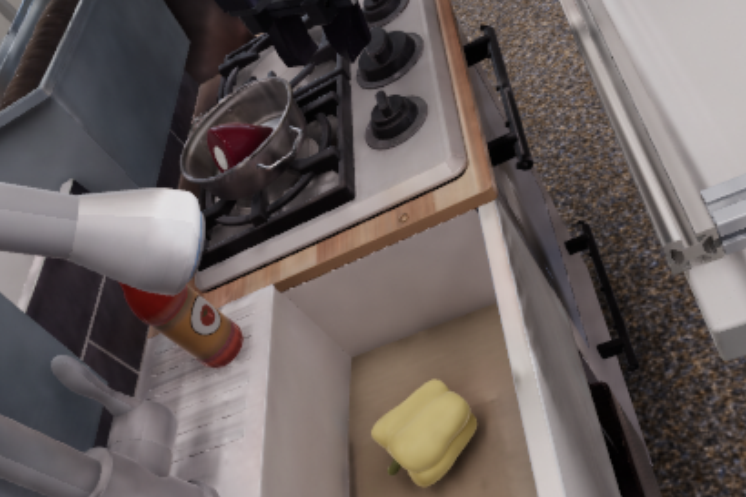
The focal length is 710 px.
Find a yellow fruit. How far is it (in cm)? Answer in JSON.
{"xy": [437, 410], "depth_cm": 41.9}
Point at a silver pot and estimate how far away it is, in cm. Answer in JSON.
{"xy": [270, 111], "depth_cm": 53.9}
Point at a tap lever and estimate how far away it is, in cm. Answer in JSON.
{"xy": [153, 425], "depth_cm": 37.8}
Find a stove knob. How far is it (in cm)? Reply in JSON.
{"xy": [372, 59], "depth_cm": 52.5}
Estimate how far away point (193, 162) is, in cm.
52.1
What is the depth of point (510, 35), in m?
1.43
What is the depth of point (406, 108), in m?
0.47
